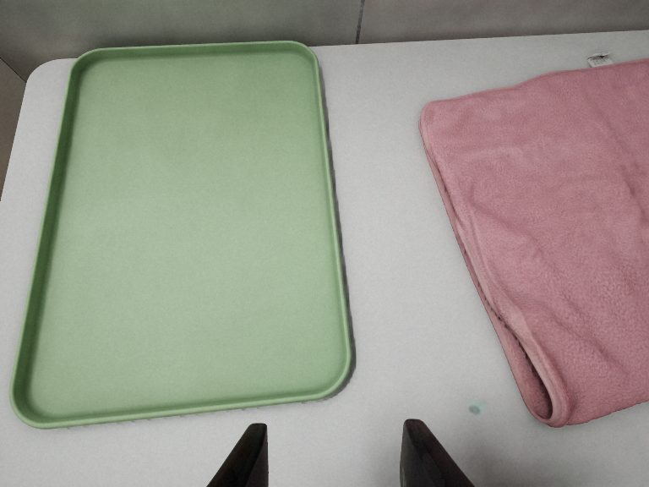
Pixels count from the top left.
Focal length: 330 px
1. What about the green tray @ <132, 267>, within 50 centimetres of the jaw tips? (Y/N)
Y
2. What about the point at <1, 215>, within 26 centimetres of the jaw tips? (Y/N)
N
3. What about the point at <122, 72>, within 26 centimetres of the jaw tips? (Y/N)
N
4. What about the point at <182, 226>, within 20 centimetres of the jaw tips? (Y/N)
N
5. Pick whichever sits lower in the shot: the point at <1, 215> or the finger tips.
the finger tips
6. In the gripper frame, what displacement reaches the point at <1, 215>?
30.7 centimetres left / 4.0 centimetres up / 22.8 centimetres forward
